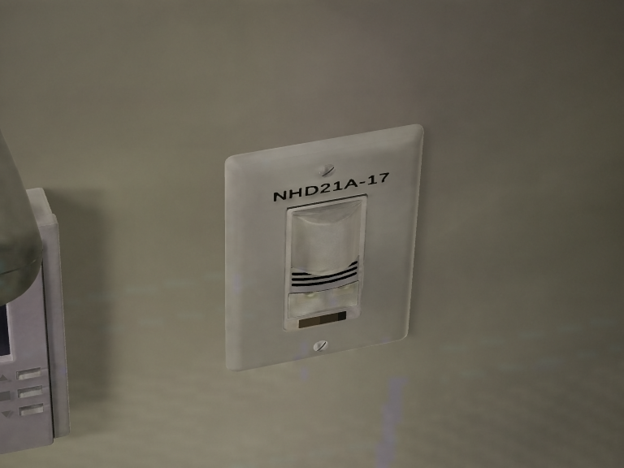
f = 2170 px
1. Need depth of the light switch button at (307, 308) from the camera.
87.2 centimetres
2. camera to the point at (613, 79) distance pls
84.3 centimetres
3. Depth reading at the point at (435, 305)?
90.4 centimetres
